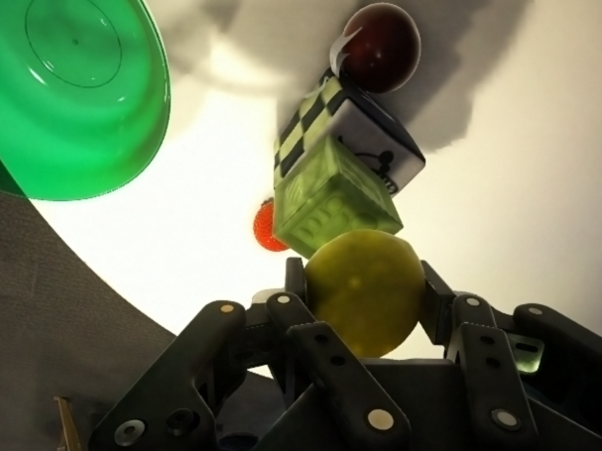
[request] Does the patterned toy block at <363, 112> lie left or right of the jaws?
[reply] right
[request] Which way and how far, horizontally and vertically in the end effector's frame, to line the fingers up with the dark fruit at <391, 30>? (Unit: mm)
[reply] 33 millimetres to the right, 118 millimetres up
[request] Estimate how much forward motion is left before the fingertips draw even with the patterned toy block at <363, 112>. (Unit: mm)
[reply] approximately 74 millimetres
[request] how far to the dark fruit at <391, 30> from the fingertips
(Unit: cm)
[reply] approximately 15.4 centimetres
